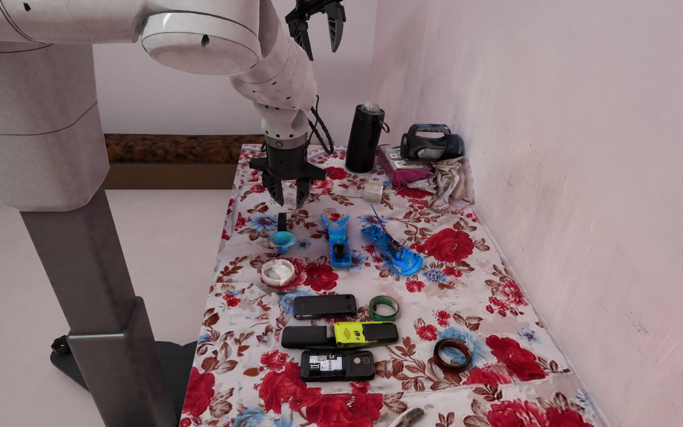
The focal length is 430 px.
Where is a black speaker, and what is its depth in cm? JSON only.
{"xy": [372, 121], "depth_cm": 107.1}
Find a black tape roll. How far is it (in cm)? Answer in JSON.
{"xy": [466, 364], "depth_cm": 64.0}
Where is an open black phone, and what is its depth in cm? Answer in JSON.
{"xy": [350, 362], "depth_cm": 64.2}
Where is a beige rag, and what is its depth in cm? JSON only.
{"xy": [446, 173], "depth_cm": 106.7}
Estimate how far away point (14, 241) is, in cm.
203.4
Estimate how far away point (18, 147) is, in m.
0.585
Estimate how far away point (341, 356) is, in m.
0.649
